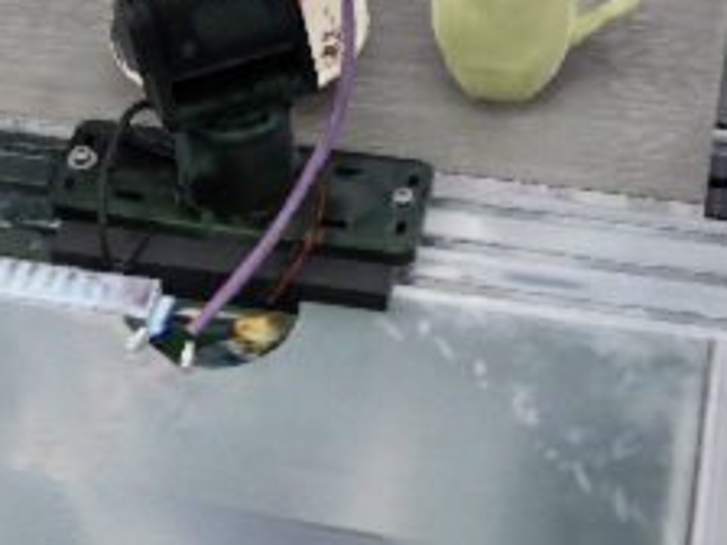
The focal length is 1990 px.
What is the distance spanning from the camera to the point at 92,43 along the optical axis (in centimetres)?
118.3

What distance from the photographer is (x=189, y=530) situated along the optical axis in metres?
0.929

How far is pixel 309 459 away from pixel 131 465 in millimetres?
86

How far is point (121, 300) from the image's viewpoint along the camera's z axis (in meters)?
1.030

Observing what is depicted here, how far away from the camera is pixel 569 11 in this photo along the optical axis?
1096 millimetres

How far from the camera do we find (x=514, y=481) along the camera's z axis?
37.27 inches

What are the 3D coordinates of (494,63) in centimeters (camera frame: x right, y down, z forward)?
(7.2, -11.5, 110.0)

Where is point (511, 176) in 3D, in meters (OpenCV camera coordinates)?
(0.080, -0.052, 1.095)

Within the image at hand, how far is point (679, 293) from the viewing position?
3.383ft

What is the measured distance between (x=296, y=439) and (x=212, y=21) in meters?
0.207

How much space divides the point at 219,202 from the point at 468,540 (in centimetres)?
22.4

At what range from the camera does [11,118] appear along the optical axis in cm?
113.7

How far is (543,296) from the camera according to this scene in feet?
3.409

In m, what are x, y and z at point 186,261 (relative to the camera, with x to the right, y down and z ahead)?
(-0.092, -0.006, 1.032)

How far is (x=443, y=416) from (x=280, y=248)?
13.0 centimetres

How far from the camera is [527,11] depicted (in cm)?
107.3
